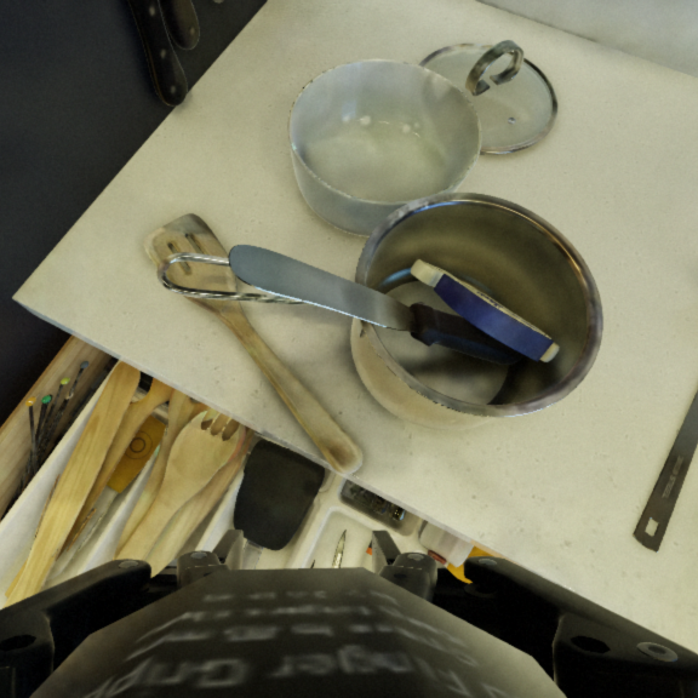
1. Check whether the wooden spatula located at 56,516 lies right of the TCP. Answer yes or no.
No
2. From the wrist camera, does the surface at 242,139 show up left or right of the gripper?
Left
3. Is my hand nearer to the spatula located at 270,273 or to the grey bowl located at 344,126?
The spatula
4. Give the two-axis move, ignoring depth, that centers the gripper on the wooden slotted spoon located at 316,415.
6 mm to the right / 53 mm up
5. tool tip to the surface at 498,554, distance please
Around 245 mm
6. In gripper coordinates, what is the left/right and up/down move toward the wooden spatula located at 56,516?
266 mm to the left / 53 mm down
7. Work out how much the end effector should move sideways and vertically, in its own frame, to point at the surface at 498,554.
152 mm to the right / 57 mm down
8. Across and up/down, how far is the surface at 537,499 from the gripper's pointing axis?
186 mm to the right / 15 mm down
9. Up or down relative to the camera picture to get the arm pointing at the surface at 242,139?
Up
